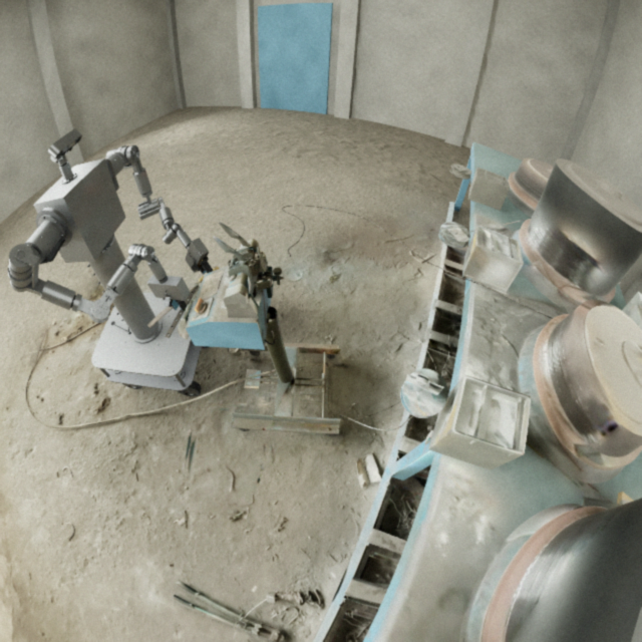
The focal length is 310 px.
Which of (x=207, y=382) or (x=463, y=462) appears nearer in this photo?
(x=463, y=462)

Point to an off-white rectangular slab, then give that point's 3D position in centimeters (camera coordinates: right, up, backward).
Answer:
(370, 462), at (26.2, -75.0, -153.3)

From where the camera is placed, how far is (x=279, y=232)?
2.731m

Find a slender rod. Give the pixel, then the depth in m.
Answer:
(262, 629), 0.966 m

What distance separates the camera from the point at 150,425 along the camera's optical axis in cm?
161.7

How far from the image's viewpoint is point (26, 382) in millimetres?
1668

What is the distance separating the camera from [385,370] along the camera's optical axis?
1.909 metres

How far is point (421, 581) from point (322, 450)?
1.059m

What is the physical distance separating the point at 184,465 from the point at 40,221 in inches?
54.65

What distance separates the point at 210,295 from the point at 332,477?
110.4cm

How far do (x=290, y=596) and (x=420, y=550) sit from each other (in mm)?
956

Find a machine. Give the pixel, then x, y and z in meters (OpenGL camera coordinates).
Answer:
(246, 302), at (-0.237, 0.059, -0.976)

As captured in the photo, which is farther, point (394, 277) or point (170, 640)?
point (394, 277)

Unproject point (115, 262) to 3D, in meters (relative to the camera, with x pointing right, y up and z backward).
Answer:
(-0.859, 0.246, -1.108)

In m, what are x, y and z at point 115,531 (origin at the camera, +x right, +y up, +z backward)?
(-1.135, -1.162, -1.201)

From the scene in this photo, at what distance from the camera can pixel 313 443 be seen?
1.631 m

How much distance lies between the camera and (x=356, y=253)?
258.8 centimetres

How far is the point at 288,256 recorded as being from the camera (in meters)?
2.534

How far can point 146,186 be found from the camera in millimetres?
1246

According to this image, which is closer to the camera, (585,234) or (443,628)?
(443,628)
